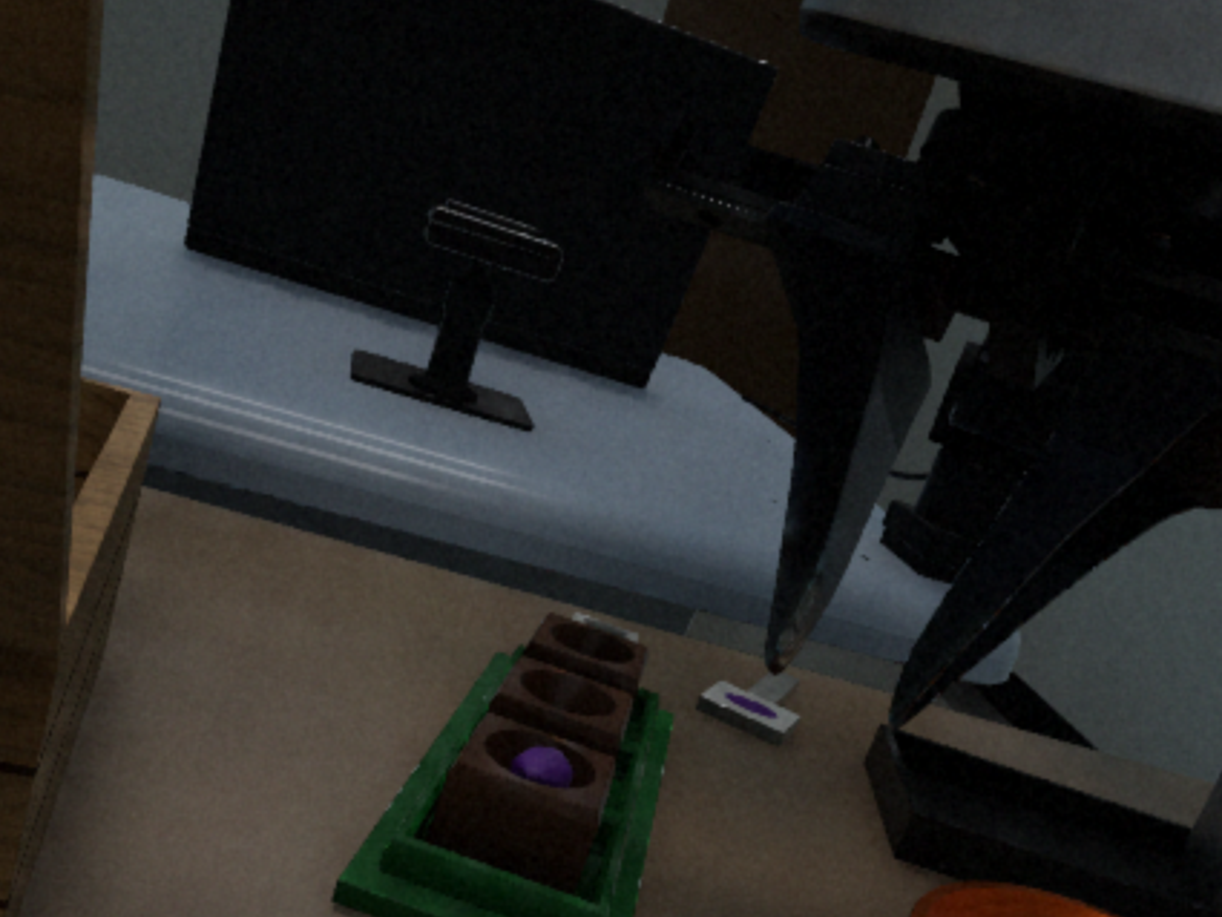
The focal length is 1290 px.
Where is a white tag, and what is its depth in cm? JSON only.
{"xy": [754, 711], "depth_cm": 39.2}
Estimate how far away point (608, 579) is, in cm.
65.7
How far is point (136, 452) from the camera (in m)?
0.24
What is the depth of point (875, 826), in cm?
35.2
